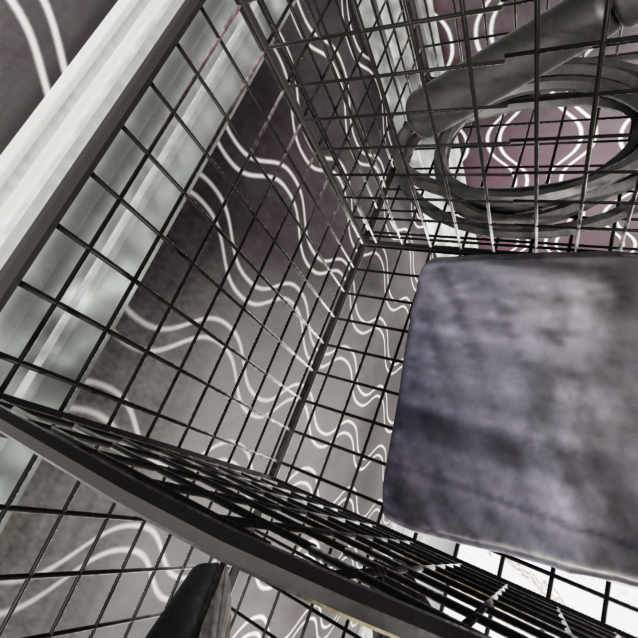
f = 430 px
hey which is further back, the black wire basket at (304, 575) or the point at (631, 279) the point at (631, 279)
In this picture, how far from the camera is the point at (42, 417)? 81 millimetres
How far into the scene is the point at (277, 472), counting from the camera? 170 millimetres
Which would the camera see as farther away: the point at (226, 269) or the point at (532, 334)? the point at (226, 269)
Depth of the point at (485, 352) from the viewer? 142 millimetres
